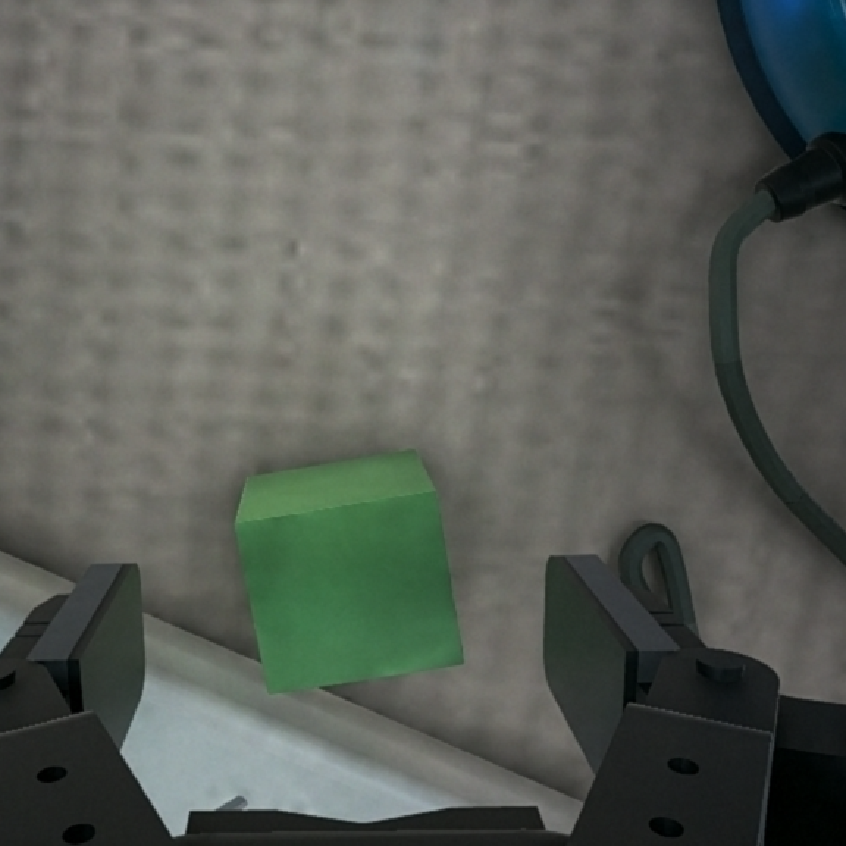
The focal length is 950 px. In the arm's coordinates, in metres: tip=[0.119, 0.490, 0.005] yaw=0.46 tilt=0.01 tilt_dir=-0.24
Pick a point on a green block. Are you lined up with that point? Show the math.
Green block: pixel (357, 539)
Spot straight below the gripper: (338, 574)
Error right in the image ≈ 0.003 m
Error up in the image ≈ 0.006 m
Image right, in the arm's axes = (cos(yaw), sin(yaw)) = (cos(0.46), sin(0.46)) = (0.896, 0.444)
Image up, in the arm's axes = (-sin(yaw), cos(yaw)) = (-0.444, 0.896)
Move = error right × image right + error up × image up = 0.003 × (0.896, 0.444) + 0.006 × (-0.444, 0.896) = (0.000, 0.007) m
Target = tip + move = (0.119, 0.490) + (0.000, 0.007) = (0.119, 0.497) m
Length of the move = √(0.000² + 0.007²) = 0.007 m
Lined up (within 0.02 m)? 0.007 < 0.02, so yes
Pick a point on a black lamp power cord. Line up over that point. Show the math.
Black lamp power cord: pixel (718, 307)
Spot straight below the gripper: (338, 574)
Error right in the image ≈ 0.069 m
Error up in the image ≈ 0.044 m
Image right, in the arm's axes = (cos(yaw), sin(yaw)) = (cos(0.46), sin(0.46)) = (0.896, 0.444)
Image up, in the arm's axes = (-sin(yaw), cos(yaw)) = (-0.444, 0.896)
Move = error right × image right + error up × image up = 0.069 × (0.896, 0.444) + 0.044 × (-0.444, 0.896) = (0.042, 0.070) m
Target = tip + move = (0.119, 0.490) + (0.042, 0.070) = (0.161, 0.560) m
Length of the move = √(0.042² + 0.070²) = 0.082 m
Lined up before moving (within 0.02 m)? 0.082 ≥ 0.02, so no
